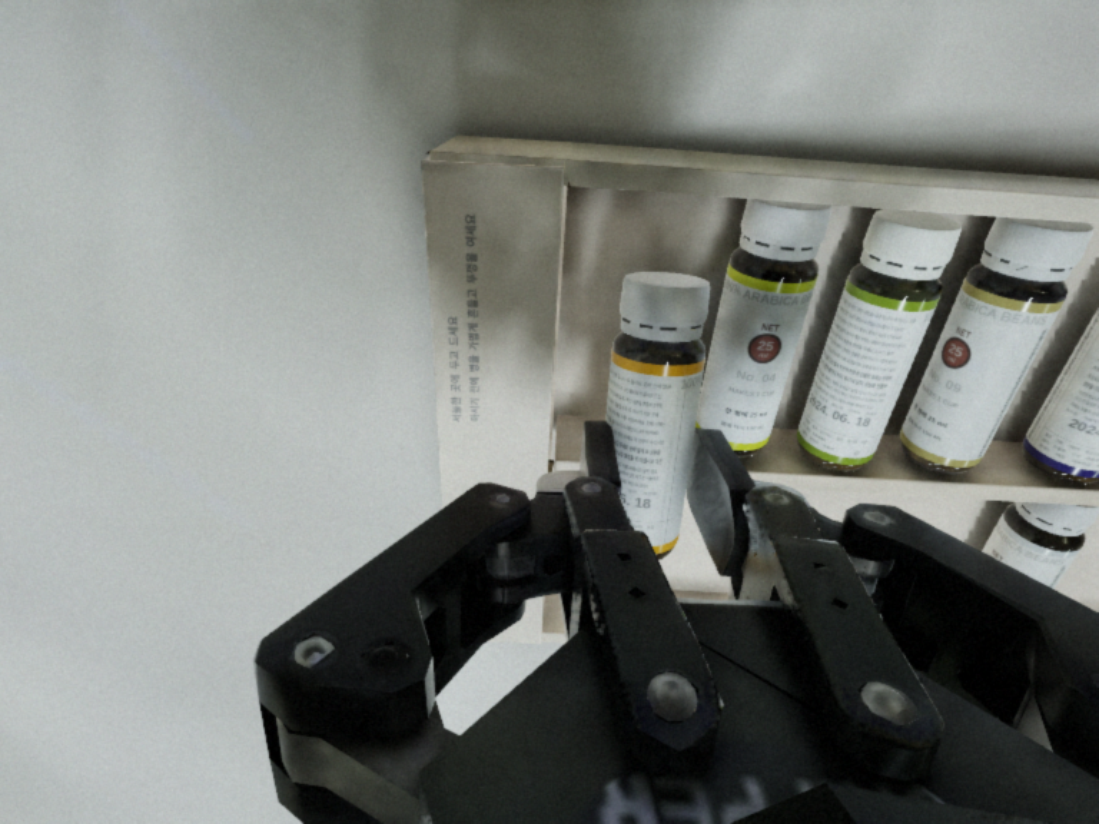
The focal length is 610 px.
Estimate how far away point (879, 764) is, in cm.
7.0
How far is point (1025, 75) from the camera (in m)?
0.16
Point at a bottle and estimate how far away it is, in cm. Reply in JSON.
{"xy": [998, 345], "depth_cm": 17.1}
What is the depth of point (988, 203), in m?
0.15
